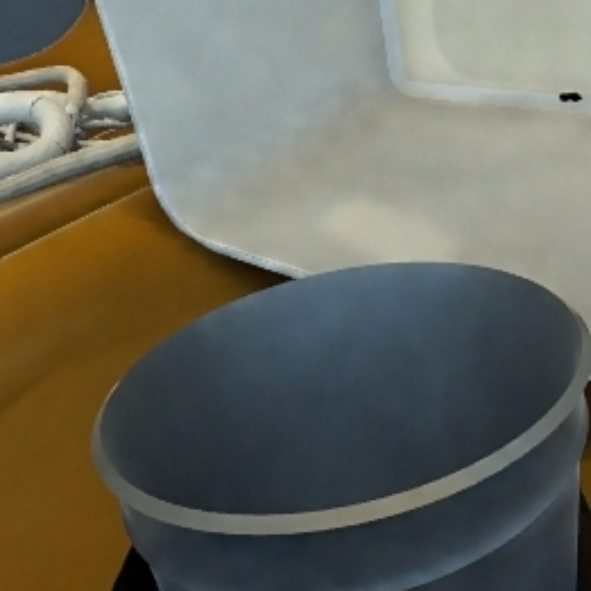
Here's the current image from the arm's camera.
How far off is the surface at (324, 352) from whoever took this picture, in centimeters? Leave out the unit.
14.6
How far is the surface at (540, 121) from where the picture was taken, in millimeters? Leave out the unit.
288
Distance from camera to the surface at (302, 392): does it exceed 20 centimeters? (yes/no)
No.
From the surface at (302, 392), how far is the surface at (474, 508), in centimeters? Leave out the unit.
7.2
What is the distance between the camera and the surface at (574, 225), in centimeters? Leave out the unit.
21.9
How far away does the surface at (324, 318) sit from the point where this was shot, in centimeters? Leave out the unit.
14.5
